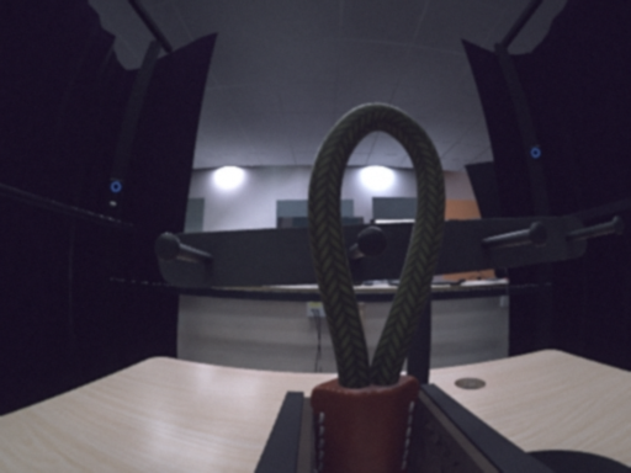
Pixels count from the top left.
In the depth comparison of the dark key stand at (247,256) and the point at (419,169), the closer one is the point at (419,169).
From the lens, the keychain at (353,415) is about 2 in away.
The camera sees the point at (468,238) at a depth of 5 in.
The point at (154,198) has a depth from the camera of 51 in.
The point at (513,355) sits 43 in from the camera.
The camera depth at the point at (560,287) is 45 in.
The point at (605,290) sits 31 in from the camera.
